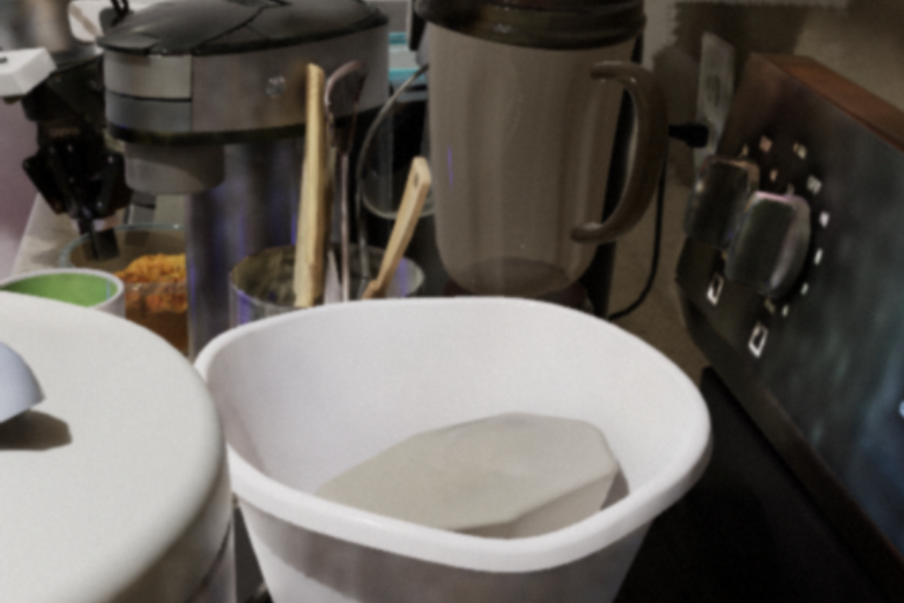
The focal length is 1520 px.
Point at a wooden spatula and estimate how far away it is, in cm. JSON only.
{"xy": [397, 247], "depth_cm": 88.0}
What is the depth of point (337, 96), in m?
0.99
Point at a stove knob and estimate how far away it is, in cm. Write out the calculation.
Location: (776, 221)
Opposite edges: (755, 289), (786, 194)
Apparent size = sqrt((786 - 755)^2 + (289 - 194)^2) = 100 px
Real size ≈ 5.0 cm
Distance = focal length * real size / apparent size = 1520 * 5.0 / 100 = 76.0 cm
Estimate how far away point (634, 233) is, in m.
1.54
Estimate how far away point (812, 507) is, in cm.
77.1
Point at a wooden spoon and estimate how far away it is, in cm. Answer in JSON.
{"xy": [311, 260], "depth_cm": 97.2}
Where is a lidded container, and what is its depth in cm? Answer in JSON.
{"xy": [547, 86], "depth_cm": 90.6}
